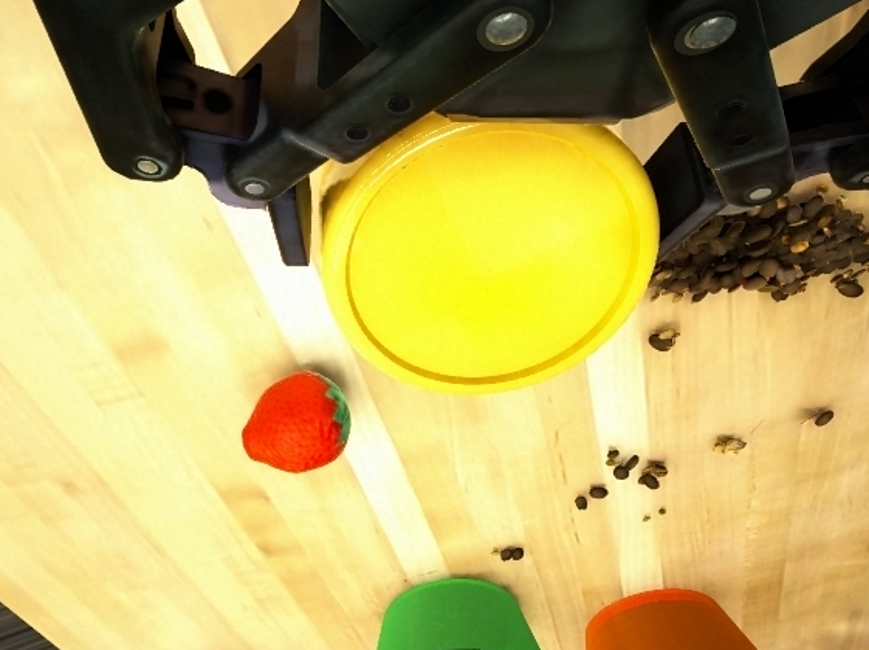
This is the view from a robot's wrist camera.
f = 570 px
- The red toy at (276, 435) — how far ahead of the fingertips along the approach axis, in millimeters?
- roughly 97 mm
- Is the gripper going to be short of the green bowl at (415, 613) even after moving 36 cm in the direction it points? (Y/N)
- N
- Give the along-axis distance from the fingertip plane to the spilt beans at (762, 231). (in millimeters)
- roughly 41 mm
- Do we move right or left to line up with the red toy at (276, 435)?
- left
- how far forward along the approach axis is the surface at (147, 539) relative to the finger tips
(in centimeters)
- roughly 22.7 cm
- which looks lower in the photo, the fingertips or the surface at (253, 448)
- the surface at (253, 448)
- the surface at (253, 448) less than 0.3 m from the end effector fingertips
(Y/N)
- Y
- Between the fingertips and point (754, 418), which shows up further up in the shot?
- the fingertips
